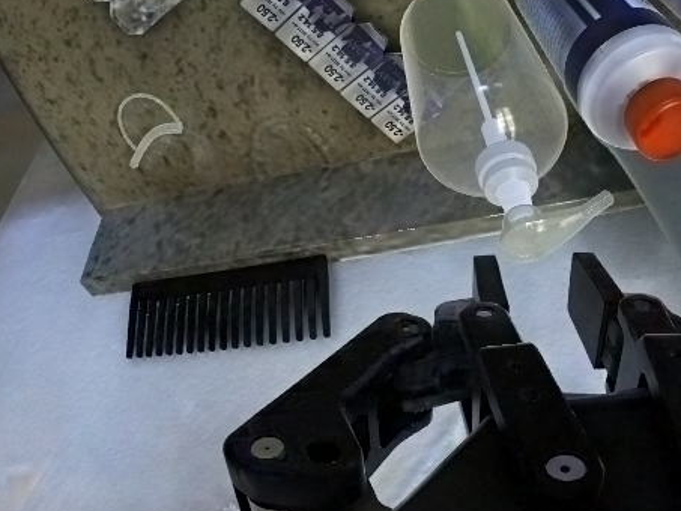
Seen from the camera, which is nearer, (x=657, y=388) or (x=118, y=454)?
(x=657, y=388)

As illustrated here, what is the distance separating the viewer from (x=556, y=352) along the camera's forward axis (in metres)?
0.29

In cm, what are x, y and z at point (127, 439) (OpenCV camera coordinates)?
(-14.0, 12.0, 31.7)

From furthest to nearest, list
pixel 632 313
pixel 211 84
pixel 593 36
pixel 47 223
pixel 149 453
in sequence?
pixel 47 223, pixel 211 84, pixel 149 453, pixel 593 36, pixel 632 313

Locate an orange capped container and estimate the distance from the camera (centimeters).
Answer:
(585,51), 19.9 centimeters

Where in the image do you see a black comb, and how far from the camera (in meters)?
[314,268], 0.352 meters

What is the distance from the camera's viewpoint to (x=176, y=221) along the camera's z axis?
1.314ft

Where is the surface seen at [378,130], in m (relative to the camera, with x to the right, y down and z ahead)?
(0.026, -0.089, 0.373)

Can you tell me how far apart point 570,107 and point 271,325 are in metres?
0.26

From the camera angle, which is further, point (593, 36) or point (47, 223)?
point (47, 223)

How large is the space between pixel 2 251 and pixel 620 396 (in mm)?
554

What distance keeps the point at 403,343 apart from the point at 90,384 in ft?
1.03

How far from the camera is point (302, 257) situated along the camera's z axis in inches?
14.10

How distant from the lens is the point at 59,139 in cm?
37.6

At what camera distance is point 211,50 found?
1.055 feet

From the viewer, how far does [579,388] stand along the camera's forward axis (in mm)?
268

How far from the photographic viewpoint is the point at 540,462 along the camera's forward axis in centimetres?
7.0

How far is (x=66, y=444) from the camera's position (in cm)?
32.3

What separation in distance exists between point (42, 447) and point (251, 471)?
1.084 ft

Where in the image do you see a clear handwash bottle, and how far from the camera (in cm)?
[489,102], 20.8 cm
